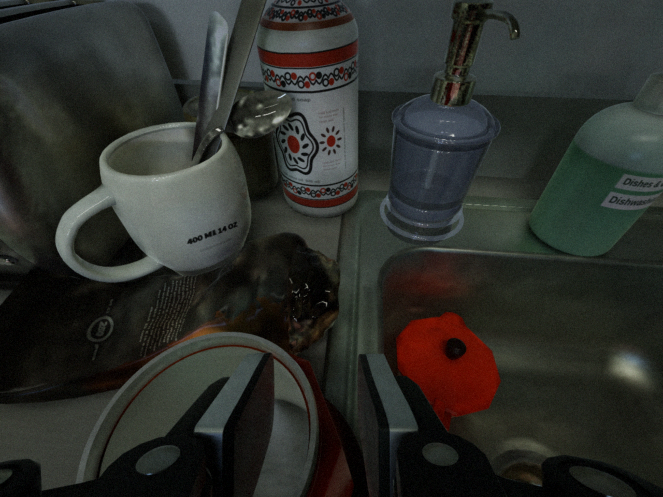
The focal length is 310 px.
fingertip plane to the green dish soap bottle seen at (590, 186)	0.186 m.
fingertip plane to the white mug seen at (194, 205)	0.131 m.
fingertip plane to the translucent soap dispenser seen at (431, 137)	0.152 m.
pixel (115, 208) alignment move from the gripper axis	0.148 m to the left, then 0.062 m up.
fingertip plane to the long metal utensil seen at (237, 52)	0.146 m.
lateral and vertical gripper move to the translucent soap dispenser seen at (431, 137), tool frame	0.079 m to the right, then 0.116 m up.
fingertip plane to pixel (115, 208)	0.136 m.
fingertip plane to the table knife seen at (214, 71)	0.147 m.
